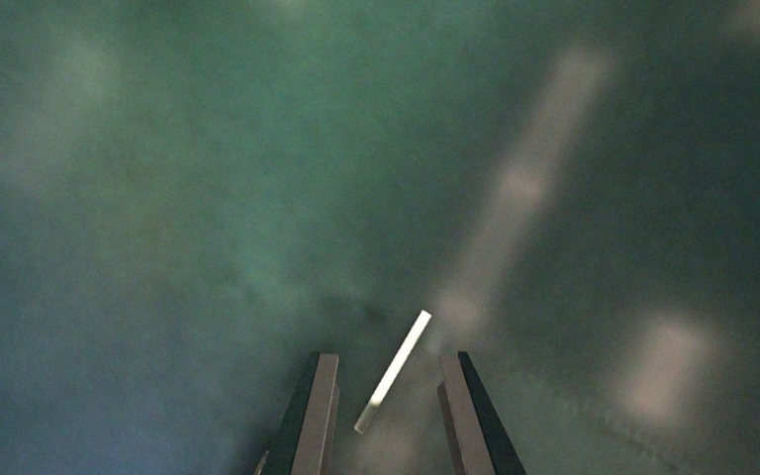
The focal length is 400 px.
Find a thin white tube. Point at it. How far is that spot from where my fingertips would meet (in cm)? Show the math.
Where the fingertips would meet: at (388, 370), depth ~ 17.4 cm
Thin white tube: at (415, 332), depth ~ 18.8 cm
Ahead = object depth - fingertip depth = 18.8 - 17.4 = 1.4 cm
Right of the fingertips ~ 1.3 cm
Down from the fingertips ~ -1.3 cm
Total distance = sqrt(ahead**2 + right**2 + down**2) = sqrt(1.4**2 + 1.3**2 + (-1.3)**2) = 2.3 cm
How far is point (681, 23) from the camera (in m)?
0.211
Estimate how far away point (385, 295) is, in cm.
19.5
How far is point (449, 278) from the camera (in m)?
0.196
